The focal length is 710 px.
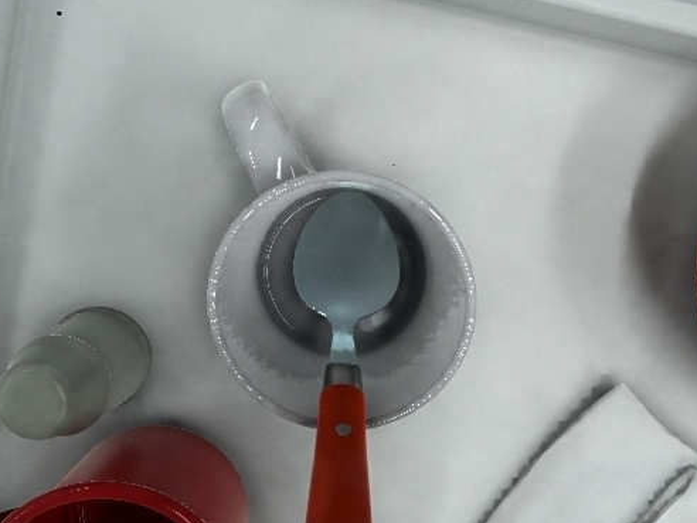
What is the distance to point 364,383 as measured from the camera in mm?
258

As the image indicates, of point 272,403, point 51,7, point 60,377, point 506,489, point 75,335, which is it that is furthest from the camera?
point 506,489

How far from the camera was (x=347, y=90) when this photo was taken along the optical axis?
30.2 centimetres

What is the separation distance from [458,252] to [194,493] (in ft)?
0.44

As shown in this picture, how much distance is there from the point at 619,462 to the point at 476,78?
179 mm

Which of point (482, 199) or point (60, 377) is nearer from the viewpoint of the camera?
point (60, 377)

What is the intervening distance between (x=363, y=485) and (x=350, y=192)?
0.14 m

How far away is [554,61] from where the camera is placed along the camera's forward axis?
0.989ft

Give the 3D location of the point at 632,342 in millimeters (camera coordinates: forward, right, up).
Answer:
(314, 128, -36)

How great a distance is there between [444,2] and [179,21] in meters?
0.11

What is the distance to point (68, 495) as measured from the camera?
233mm

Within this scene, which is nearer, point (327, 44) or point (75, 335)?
point (75, 335)

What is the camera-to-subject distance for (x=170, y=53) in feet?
0.98

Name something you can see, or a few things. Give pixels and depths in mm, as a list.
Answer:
- red utensil (366, 255): 287 mm
- grey shaker (119, 353): 282 mm

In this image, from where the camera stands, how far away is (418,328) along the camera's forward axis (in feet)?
0.92

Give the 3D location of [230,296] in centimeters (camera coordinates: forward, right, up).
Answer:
(23.4, -3.9, -1.2)

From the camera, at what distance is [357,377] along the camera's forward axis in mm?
224

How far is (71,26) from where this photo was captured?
298mm
